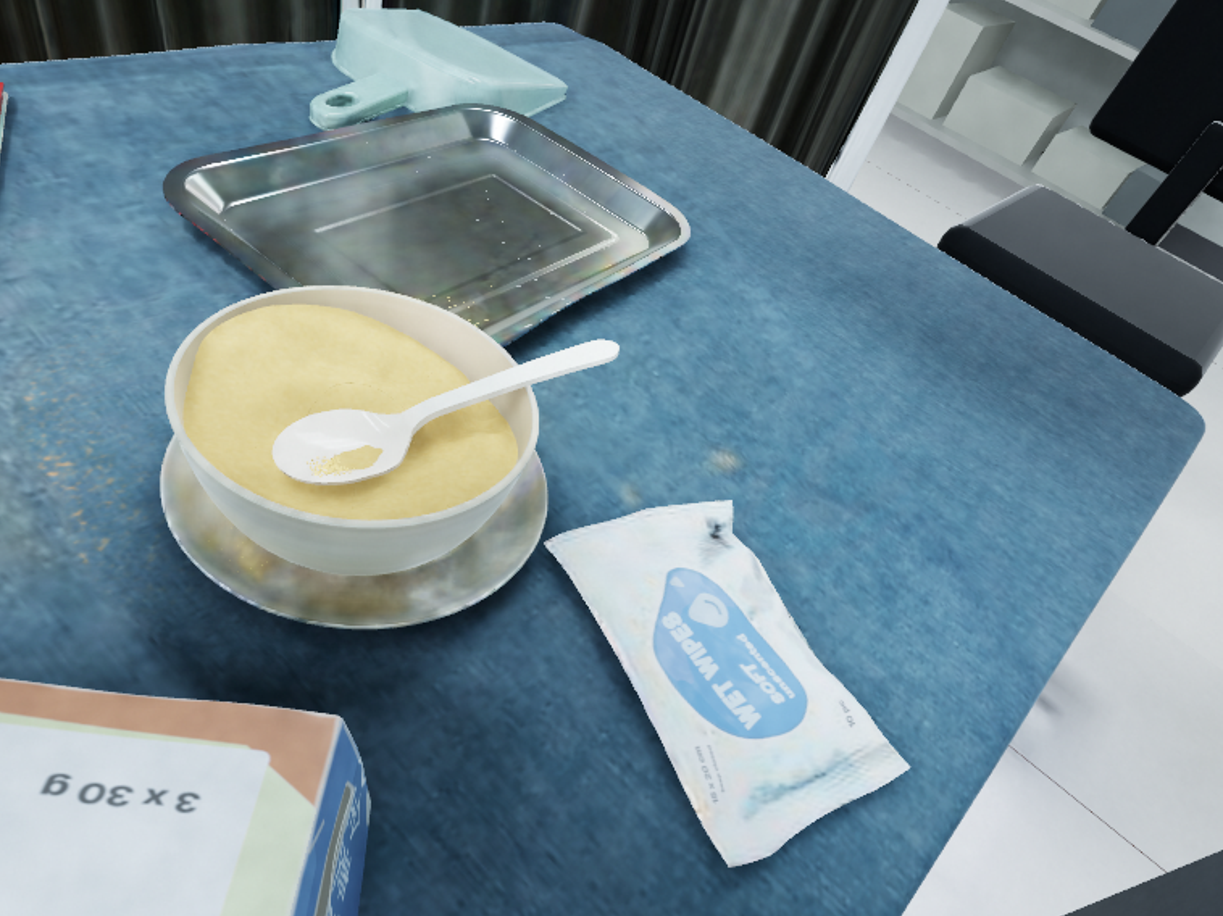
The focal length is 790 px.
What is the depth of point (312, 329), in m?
0.29
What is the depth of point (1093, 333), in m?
1.21
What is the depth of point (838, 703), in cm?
28.6
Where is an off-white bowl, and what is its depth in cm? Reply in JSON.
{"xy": [413, 316], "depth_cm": 30.3}
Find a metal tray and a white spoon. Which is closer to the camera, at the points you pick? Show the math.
Metal tray: at (470, 171), depth ≈ 49.0 cm
White spoon: at (305, 445), depth ≈ 26.1 cm
Depths: 26.1 < 49.0
Answer: white spoon
